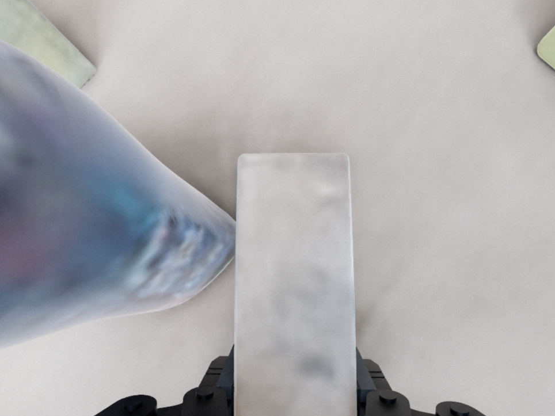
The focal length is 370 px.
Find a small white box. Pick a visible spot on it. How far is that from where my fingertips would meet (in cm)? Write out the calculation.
Where the fingertips would meet: at (294, 374), depth ~ 14.5 cm
Small white box: at (303, 404), depth ~ 11.0 cm
Forward = object depth - fingertip depth = 11.0 - 14.5 = -3.5 cm
Right of the fingertips ~ 0.3 cm
Down from the fingertips ~ -0.5 cm
Straight-line distance = sqrt(forward**2 + right**2 + down**2) = sqrt((-3.5)**2 + 0.3**2 + (-0.5)**2) = 3.5 cm
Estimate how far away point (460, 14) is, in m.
0.200
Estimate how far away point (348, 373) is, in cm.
11.1
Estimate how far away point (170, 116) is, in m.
0.194
